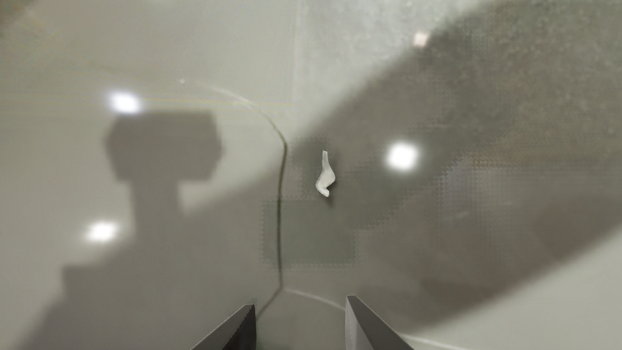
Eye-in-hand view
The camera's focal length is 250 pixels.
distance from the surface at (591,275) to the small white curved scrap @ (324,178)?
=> 14.3 centimeters.
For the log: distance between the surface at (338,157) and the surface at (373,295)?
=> 7.2 centimeters.
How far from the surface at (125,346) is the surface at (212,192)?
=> 9.0 centimeters.
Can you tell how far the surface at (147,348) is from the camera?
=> 12.7 centimeters.
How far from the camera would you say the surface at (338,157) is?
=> 12.6 centimeters.
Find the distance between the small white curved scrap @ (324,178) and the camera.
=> 12.4 centimeters.
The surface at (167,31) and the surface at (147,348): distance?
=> 16.1 centimeters.
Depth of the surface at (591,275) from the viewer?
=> 12.6 centimeters.
